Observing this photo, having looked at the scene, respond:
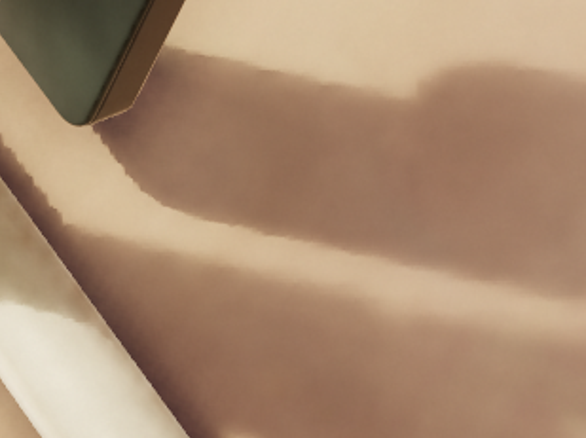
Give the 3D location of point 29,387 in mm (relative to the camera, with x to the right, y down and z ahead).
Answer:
(-28, 18, 500)

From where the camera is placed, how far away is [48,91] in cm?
51.7

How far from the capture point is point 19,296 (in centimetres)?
50.2

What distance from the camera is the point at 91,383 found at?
498mm

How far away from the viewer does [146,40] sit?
0.505 metres

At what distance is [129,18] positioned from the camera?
500mm

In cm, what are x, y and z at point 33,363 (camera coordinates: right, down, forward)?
(-2.7, 1.5, 49.9)

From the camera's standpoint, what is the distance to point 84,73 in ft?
1.673

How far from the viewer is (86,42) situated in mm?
508

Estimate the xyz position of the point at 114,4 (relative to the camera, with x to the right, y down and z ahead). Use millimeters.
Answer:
(-19, -23, 501)

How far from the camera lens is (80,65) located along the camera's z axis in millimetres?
510

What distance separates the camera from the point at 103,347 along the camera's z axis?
50.1 centimetres
